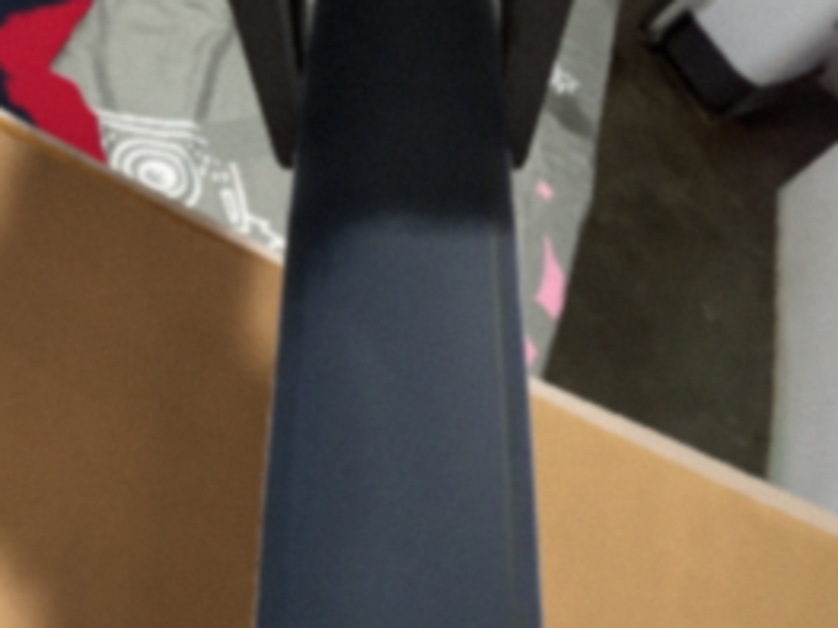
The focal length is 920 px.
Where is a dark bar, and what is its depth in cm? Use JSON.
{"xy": [387, 460], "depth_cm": 11.8}
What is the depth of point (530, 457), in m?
0.120
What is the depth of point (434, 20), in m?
0.168
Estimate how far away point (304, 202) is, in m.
0.143
